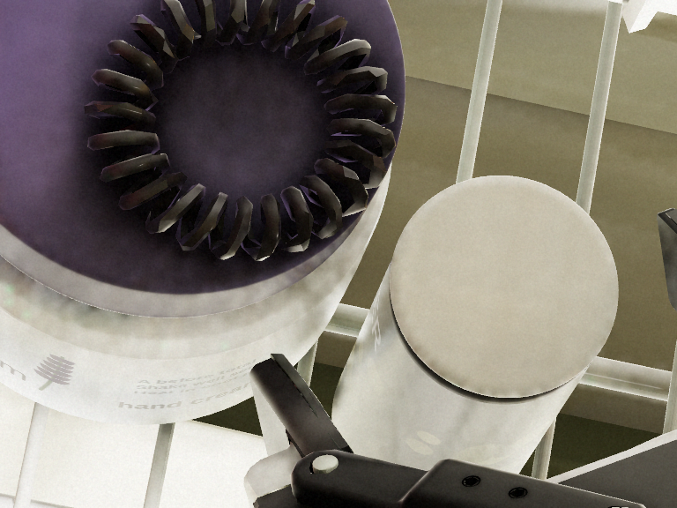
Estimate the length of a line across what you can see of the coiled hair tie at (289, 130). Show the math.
True size ≈ 4.8 cm
Endpoints: (117, 130), (391, 130)
Size in pixels = 391 − 117 = 274 px
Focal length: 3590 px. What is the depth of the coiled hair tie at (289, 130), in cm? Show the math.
Depth = focal length × true size / size in pixels = 3590 × 4.8 / 274 = 62.9 cm
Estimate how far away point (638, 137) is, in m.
1.412
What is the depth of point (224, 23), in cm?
65.1
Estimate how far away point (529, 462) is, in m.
1.812
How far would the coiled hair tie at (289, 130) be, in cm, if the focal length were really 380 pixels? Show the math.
Depth = focal length × true size / size in pixels = 380 × 4.8 / 274 = 6.7 cm
